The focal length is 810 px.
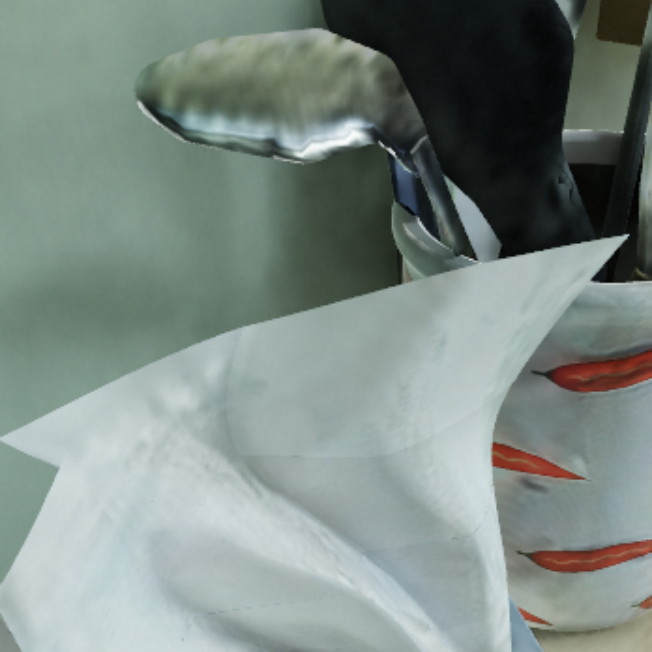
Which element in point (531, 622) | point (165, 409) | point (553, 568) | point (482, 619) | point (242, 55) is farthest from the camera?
point (531, 622)

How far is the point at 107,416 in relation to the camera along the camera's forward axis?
0.124 metres

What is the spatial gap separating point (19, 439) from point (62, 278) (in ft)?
0.475

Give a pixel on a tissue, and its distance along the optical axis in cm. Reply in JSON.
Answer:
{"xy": [117, 542], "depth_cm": 12.3}

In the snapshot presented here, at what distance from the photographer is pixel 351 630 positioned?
163 mm

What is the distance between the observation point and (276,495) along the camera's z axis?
0.151 m

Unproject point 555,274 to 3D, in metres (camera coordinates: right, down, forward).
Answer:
(0.036, -0.008, 0.130)

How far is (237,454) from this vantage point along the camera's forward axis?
0.146m

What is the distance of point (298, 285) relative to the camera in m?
0.325

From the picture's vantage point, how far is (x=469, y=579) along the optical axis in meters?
0.169

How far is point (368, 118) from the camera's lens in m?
0.236

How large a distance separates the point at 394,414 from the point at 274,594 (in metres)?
0.043

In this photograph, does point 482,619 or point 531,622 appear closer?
point 482,619

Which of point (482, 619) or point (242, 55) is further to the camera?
point (242, 55)

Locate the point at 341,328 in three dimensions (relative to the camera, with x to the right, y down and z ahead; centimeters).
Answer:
(0.3, 0.1, 13.3)

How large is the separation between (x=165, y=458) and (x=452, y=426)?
5.3 cm

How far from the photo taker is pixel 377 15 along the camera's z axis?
0.756 ft

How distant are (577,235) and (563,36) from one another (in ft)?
0.209

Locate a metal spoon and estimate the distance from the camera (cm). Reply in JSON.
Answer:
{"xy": [270, 94], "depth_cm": 21.3}
